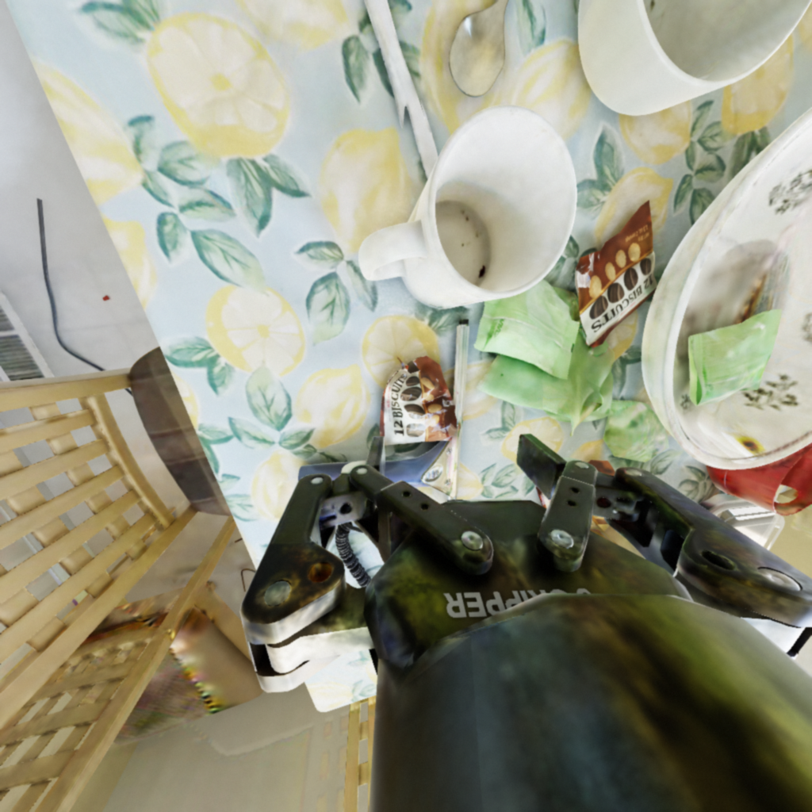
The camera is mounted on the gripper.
### Looking down from my wrist, is the silver spoon off to my left?
Options: No | Yes
No

### The gripper must shift which way to line up with the green packet near 743,360, left or right?
Options: left | right
right

### How far does the arm still need to advance before the fingertips are even with the white mug near 476,220?
Options: 4.6 cm | 2.5 cm | 8.5 cm
8.5 cm

### Before grasping the white mug near 476,220, what lateral and vertical alignment move is needed?
Options: 3.3 cm to the right, then 15.9 cm up | 3.3 cm to the left, then 15.9 cm up | 3.3 cm to the left, then 15.9 cm down | 3.3 cm to the right, then 15.9 cm down
3.3 cm to the right, then 15.9 cm up

### Tool tip moves 10 cm along its heading. Still short of the brown snack packet near 423,408 afterwards?
Options: No | Yes
No

### Am I to the right of the light green packet near 511,327, meaning I should slide left?
Options: Yes | No
No

